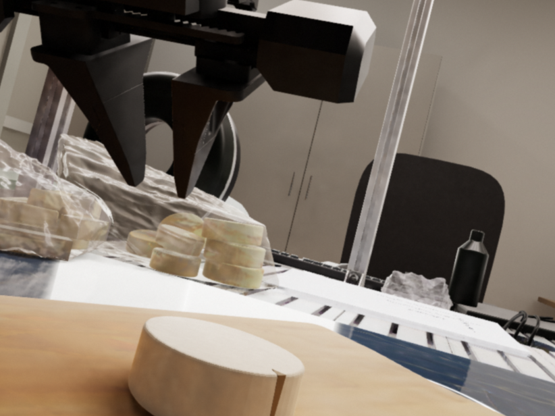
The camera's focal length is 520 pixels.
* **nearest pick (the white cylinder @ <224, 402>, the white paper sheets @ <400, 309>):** the white cylinder
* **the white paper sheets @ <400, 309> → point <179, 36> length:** 21.7 in
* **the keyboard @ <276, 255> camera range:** 37.7 in
